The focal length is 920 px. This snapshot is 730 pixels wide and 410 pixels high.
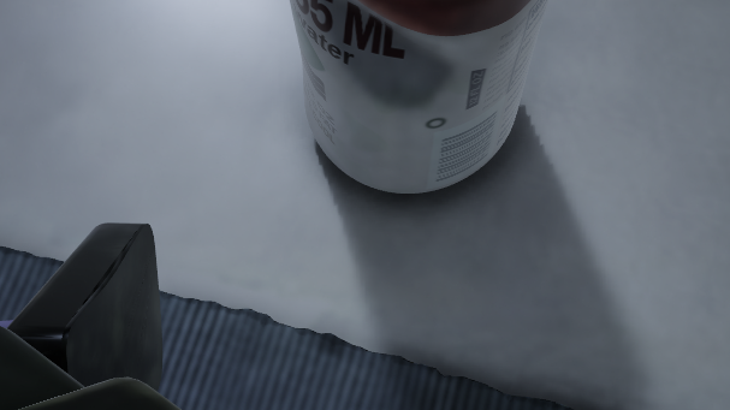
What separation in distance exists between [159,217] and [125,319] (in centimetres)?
18.3

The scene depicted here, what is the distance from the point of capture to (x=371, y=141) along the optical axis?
24.7 centimetres

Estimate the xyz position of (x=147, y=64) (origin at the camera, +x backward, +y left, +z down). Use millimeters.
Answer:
(-302, 71, -46)

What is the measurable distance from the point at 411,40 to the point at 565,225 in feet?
0.332

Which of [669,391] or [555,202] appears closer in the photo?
[669,391]

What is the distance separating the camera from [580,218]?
280 millimetres

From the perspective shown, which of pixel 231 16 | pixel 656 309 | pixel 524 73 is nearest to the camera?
pixel 524 73

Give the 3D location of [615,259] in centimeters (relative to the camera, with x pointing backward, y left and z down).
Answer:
(-27.5, -7.5, 1.6)

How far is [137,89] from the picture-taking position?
0.980ft

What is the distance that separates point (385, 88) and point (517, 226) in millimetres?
81

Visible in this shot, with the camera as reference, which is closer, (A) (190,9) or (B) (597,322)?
(B) (597,322)

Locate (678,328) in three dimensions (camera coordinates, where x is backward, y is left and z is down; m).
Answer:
(-0.267, -0.091, 0.036)

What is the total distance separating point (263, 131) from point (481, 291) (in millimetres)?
85

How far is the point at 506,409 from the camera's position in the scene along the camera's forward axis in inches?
10.05

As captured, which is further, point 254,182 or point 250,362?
point 254,182

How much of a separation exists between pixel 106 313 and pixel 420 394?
0.172m

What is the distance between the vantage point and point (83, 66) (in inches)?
11.89

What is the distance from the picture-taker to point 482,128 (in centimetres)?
24.9

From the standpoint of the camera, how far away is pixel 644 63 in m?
0.299

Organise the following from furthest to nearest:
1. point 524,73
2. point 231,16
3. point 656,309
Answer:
point 231,16, point 656,309, point 524,73

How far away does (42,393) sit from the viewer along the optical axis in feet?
0.215

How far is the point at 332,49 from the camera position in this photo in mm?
215

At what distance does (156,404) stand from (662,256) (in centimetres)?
24.2
